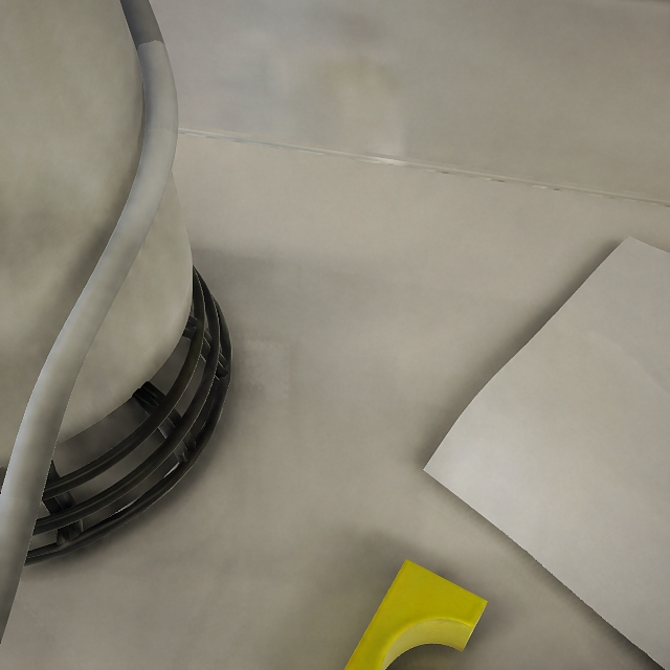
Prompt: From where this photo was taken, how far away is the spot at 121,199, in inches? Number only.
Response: 8.6

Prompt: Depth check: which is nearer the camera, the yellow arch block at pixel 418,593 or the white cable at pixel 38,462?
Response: white cable

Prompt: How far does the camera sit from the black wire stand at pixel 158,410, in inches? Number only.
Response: 11.0

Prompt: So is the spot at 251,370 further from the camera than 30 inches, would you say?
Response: No

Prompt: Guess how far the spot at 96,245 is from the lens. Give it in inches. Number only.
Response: 8.6

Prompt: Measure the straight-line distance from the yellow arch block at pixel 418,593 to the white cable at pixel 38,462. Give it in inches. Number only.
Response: 5.1

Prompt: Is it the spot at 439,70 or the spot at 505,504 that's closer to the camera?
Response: spot at 505,504

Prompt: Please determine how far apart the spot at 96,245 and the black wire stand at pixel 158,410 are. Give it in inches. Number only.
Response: 3.2

